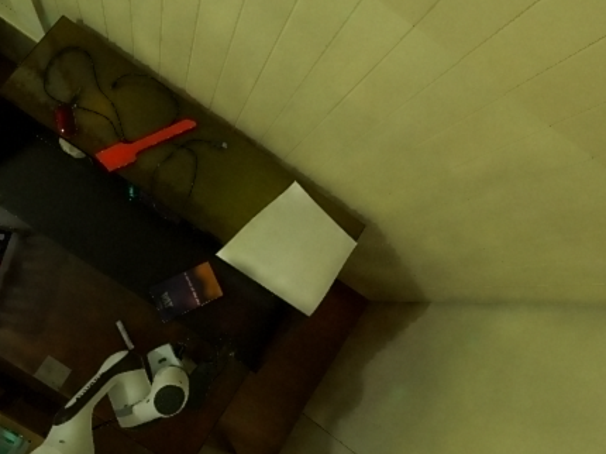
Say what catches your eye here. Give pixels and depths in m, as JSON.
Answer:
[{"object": "thick book", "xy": [190, 296], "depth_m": 1.774}, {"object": "white paper sheet", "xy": [291, 224], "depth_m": 1.639}, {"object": "orange spatula", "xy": [121, 151], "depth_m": 1.538}]

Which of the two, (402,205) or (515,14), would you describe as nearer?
(515,14)

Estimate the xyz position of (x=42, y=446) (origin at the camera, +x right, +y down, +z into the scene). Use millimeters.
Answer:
(-517, 432, 1220)

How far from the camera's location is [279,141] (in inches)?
61.87

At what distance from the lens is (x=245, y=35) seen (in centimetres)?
114.5

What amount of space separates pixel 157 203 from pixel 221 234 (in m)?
0.203

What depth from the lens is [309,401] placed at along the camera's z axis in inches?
104.57

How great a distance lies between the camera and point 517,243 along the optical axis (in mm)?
1314

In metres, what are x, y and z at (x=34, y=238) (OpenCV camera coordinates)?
(-0.767, 0.031, 1.709)

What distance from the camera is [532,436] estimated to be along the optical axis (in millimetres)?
1309

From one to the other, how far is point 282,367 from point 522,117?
1.967m

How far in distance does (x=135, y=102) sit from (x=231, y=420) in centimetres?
153.1

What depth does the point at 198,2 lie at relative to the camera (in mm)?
1129

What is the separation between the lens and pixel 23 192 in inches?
67.37

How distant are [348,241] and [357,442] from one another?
2.437ft

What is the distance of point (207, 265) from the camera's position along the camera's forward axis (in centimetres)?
179.5
